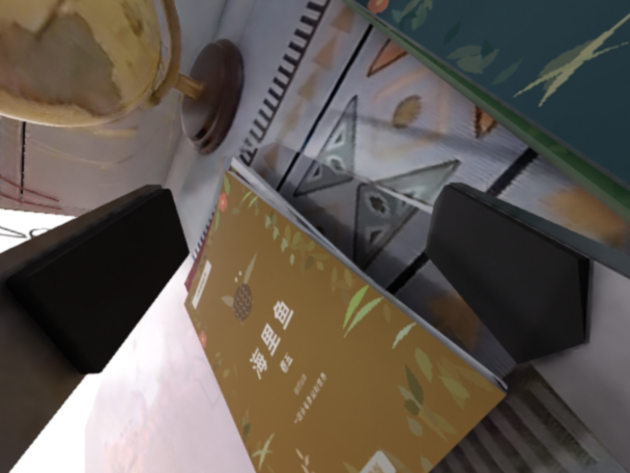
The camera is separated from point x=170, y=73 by 26.6 cm.
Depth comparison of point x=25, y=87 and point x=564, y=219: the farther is point x=25, y=87.
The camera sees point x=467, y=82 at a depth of 11.1 cm.
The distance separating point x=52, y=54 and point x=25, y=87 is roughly 3.4 cm.
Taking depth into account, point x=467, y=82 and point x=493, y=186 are 5.0 cm apart.
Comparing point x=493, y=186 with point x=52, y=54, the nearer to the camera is point x=493, y=186.
